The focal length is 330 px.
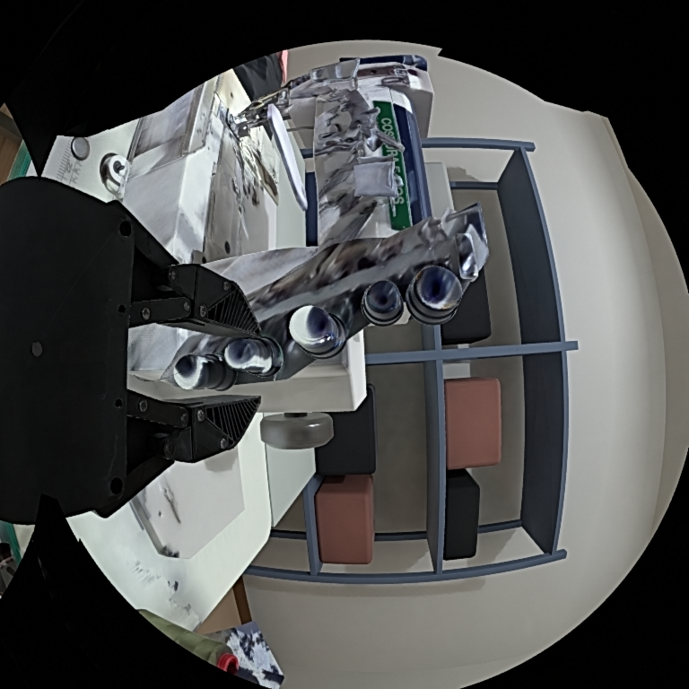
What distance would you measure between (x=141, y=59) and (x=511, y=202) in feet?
5.629

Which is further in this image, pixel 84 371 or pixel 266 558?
pixel 266 558

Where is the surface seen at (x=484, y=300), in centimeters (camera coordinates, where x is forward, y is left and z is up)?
(116.4, -52.6, 16.6)

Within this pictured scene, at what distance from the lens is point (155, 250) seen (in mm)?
107

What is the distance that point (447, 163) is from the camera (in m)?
1.595

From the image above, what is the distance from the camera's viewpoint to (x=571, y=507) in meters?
1.366

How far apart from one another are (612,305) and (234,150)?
1.943 meters

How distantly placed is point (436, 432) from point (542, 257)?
81.9 centimetres

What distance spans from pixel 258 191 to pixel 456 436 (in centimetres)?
104.3

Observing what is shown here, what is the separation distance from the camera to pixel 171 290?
119 mm

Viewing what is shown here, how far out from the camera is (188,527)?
0.337 meters

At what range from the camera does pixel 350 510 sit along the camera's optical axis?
1167 millimetres

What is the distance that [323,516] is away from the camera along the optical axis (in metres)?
1.178

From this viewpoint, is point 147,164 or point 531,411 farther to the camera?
point 531,411

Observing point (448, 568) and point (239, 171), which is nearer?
point (239, 171)

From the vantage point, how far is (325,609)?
58.68 inches

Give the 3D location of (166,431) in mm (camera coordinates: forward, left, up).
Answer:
(116, 70, -35)
